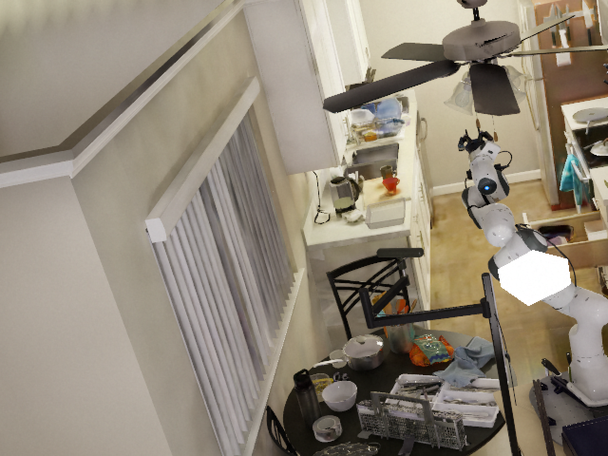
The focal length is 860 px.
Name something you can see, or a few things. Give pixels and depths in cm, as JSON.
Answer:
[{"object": "grey dishwasher cutlery basket", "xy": [439, 424], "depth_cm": 345.3}, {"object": "white cutlery tray", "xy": [448, 392], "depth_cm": 377.1}, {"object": "black chair", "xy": [356, 264], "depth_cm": 498.4}, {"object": "dark metal water bottle", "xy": [308, 391], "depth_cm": 374.3}, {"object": "ceiling fan blades", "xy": [379, 90], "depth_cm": 329.4}, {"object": "light blue towel", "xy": [462, 374], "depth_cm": 381.6}]

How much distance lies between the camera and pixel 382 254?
2980 millimetres

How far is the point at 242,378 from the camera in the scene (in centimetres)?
374.1

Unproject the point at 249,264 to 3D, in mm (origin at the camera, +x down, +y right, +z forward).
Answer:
(172, -256, 4051)

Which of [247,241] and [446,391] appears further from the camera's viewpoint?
[247,241]

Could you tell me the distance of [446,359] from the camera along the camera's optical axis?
4021 millimetres

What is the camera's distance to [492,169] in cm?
316.4

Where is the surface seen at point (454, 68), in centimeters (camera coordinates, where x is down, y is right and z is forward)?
(-60.7, 57.4, 329.5)

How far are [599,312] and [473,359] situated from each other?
1.072 metres

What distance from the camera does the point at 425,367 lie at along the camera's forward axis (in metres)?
4.051

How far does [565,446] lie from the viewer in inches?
113.60

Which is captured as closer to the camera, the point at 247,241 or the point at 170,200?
the point at 170,200

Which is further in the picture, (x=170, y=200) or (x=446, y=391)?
(x=446, y=391)

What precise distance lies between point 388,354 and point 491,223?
4.717ft

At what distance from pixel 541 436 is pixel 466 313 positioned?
2.039ft

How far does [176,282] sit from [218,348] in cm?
42.6

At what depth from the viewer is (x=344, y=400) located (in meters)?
3.825

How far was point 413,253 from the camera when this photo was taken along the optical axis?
2.914 meters
